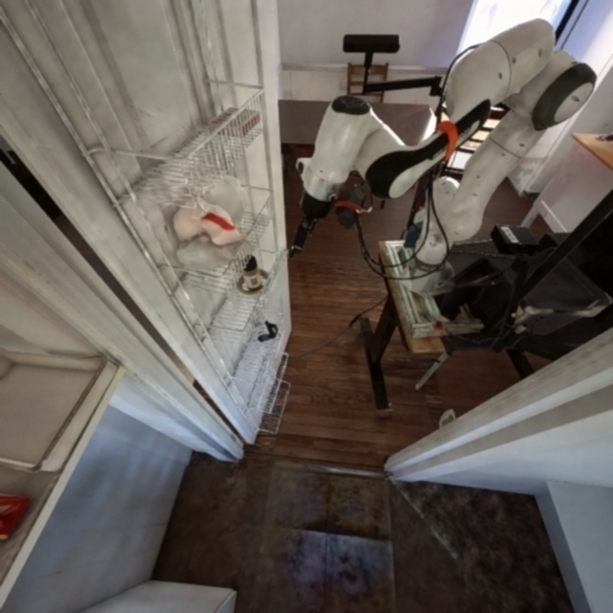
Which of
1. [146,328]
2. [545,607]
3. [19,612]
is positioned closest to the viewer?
[19,612]

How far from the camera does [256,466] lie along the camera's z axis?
1.45 m

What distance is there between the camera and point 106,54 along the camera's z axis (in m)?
0.33

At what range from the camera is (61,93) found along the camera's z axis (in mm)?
286

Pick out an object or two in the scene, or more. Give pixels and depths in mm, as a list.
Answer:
- white tray (35,456): 399 mm
- white door (93,76): 313 mm

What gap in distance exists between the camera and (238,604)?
3.732 ft

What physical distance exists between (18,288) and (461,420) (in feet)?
3.19

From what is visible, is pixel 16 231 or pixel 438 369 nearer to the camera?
pixel 16 231

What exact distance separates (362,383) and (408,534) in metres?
0.75

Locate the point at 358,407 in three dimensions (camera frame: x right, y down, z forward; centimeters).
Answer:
(31.4, 60.8, 163.4)

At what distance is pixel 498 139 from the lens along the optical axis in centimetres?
69.0

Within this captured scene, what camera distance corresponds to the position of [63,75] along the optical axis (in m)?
0.28

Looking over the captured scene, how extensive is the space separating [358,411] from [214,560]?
97.8 centimetres

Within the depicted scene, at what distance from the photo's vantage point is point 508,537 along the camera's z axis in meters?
1.27

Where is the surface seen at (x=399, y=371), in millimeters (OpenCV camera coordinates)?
(610, 423, 1775)

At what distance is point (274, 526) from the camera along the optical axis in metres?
1.29

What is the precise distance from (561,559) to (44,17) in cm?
217.5

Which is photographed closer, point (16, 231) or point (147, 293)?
point (16, 231)
